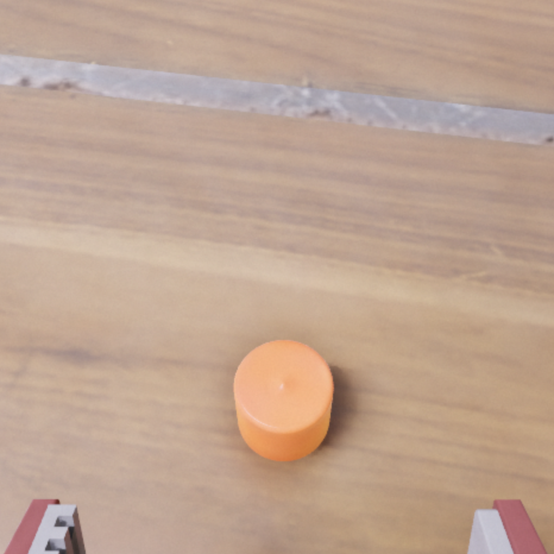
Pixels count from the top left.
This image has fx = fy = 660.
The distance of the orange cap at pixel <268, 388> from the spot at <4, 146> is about 15.2 centimeters.
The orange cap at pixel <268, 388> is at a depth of 17.5 centimeters.
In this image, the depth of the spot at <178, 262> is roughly 22.5 centimeters.
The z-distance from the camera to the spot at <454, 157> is 24.9 centimeters.
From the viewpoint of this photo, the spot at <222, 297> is 21.8 centimeters away.
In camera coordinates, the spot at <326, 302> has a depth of 21.6 centimeters.
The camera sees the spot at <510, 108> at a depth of 26.2 centimeters.
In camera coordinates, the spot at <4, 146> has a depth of 25.4 centimeters.
